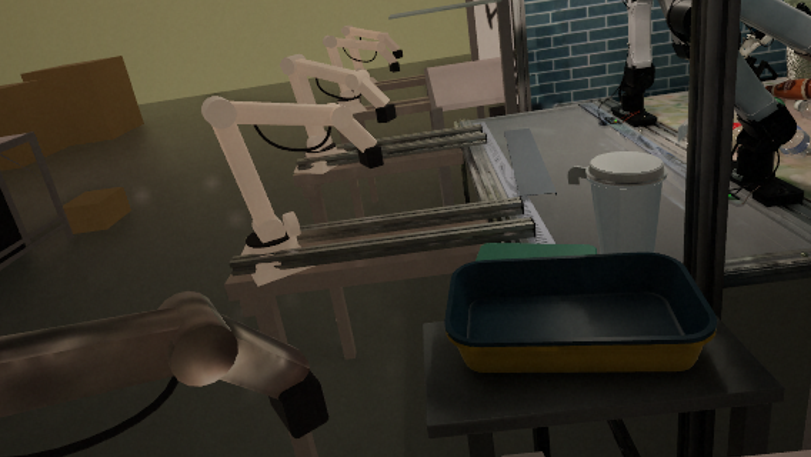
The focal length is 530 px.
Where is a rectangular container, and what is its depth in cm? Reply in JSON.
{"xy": [647, 280], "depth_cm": 76.9}
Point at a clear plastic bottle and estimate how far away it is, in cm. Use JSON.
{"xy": [810, 109], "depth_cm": 137.9}
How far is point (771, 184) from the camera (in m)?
1.02
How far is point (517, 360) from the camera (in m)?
0.66
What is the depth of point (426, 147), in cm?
164.3
